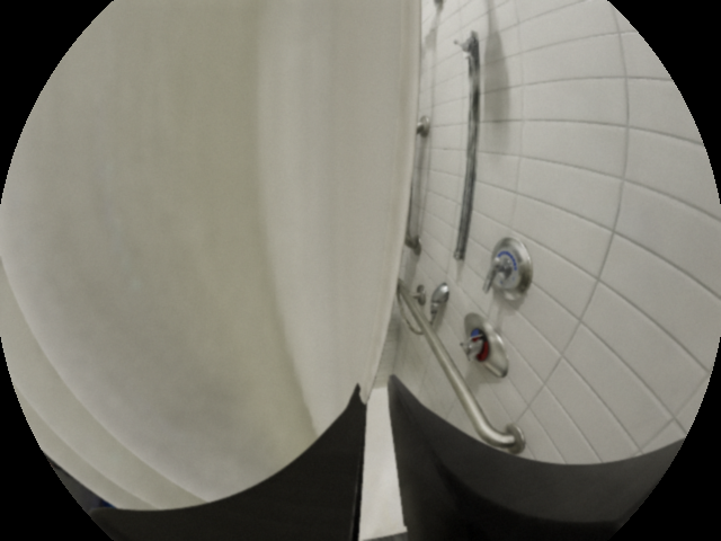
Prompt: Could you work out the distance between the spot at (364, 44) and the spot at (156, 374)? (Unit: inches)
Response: 5.6 in

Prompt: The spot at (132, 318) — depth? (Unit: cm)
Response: 6.0 cm

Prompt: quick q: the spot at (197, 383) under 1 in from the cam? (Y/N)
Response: N

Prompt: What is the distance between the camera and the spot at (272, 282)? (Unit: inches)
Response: 5.9 in

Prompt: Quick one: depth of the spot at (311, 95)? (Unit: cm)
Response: 10.9 cm

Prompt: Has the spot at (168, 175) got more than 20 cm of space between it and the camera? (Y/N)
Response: N

